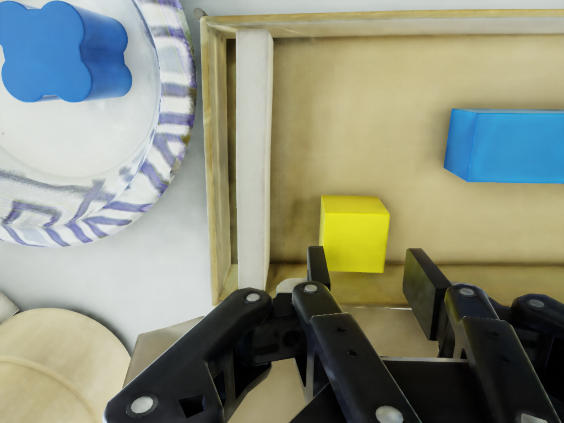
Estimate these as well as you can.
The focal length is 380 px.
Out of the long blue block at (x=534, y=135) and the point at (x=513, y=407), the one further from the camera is the long blue block at (x=534, y=135).
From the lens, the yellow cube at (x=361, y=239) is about 0.176m away.
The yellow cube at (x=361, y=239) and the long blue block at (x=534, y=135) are 0.082m apart.
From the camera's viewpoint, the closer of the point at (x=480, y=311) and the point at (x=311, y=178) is the point at (x=480, y=311).
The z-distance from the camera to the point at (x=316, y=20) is 0.137m.
